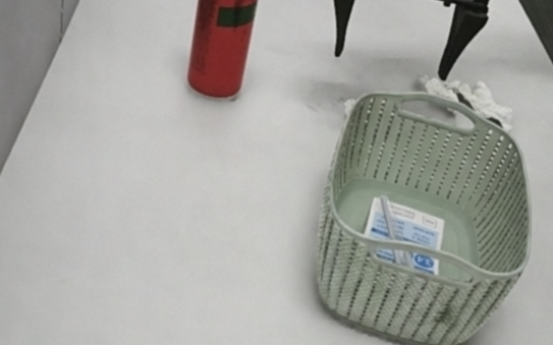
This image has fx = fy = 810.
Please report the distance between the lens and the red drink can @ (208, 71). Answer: 796 mm
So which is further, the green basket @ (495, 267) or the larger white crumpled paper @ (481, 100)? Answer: The larger white crumpled paper
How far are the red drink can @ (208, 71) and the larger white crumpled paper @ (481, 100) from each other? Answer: 313 mm
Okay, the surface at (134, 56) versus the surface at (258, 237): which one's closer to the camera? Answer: The surface at (258, 237)
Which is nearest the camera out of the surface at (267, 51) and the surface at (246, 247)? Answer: The surface at (246, 247)
